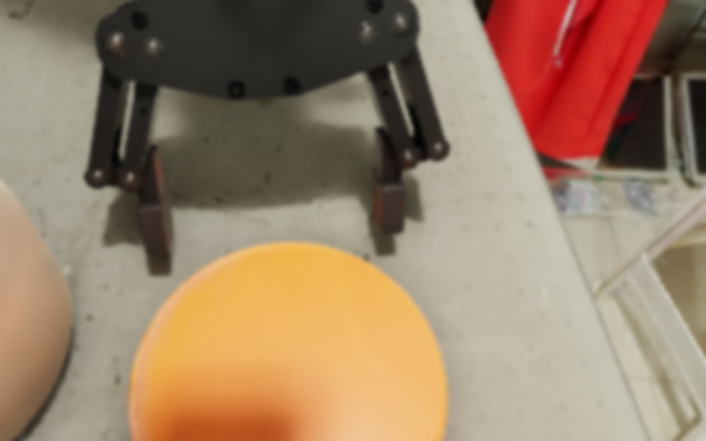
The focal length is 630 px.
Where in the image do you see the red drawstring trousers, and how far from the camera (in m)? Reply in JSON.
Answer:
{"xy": [577, 35], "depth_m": 0.907}

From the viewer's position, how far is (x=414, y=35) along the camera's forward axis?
0.177 metres

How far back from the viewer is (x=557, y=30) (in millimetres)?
909

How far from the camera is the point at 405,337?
0.188 meters

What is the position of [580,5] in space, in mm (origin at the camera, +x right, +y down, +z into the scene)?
(304, -296, 869)

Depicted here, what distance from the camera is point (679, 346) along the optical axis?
1.006 m

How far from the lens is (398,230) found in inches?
8.20

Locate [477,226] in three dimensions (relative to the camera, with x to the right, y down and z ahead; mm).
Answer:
(43, 1, 229)

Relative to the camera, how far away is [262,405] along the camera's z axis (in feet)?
0.573

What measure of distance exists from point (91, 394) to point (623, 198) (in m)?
1.234

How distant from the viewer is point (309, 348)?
0.184 meters

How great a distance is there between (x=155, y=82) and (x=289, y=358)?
0.286 ft

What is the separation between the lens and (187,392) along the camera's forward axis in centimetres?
17.5
